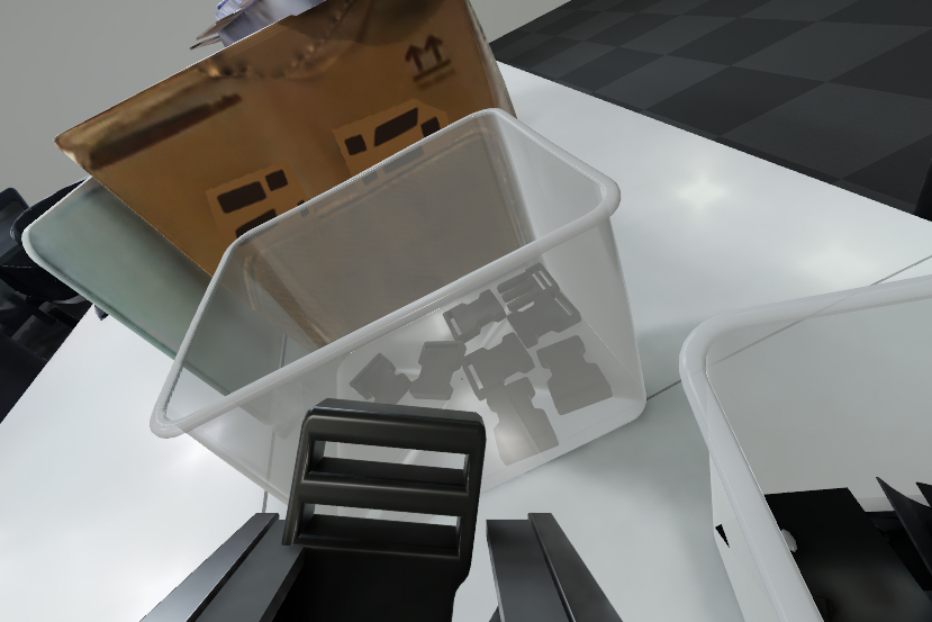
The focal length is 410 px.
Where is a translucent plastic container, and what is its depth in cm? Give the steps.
Position in the image: (528, 266)
Edges: (200, 443), (614, 235)
Apparent size = sqrt((614 - 200)**2 + (443 - 235)**2) = 463 px
Physical size ~ 24.5 cm
Depth = focal length * physical size / apparent size = 410 * 24.5 / 463 = 21.7 cm
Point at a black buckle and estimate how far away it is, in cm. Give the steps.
Position in the image: (388, 583)
Edges: (282, 535), (472, 559)
Apparent size = sqrt((472 - 282)**2 + (559 - 535)**2) = 192 px
Physical size ~ 3.0 cm
Depth = focal length * physical size / apparent size = 410 * 3.0 / 192 = 6.4 cm
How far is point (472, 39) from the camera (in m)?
0.367
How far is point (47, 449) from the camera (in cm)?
58.7
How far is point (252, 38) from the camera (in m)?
0.333
